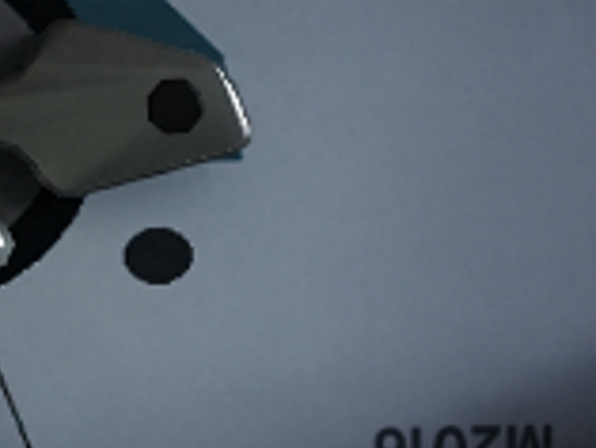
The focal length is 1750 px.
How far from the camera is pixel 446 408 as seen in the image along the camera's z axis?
107 mm

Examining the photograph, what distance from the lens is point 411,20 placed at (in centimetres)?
10.4

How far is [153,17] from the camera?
0.334 ft

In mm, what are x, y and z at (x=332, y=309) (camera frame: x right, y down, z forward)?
(2, 5, 105)

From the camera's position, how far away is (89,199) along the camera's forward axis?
0.336 ft

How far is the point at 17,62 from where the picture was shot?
101mm

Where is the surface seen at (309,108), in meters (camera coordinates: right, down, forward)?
(0.001, -0.007, 0.104)

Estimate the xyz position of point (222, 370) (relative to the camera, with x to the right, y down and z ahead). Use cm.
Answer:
(-0.5, 0.9, 10.5)

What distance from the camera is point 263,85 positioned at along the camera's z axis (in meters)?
0.103

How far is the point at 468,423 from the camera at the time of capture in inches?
4.21

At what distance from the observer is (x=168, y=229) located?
0.339 feet

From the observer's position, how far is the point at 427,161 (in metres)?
0.105
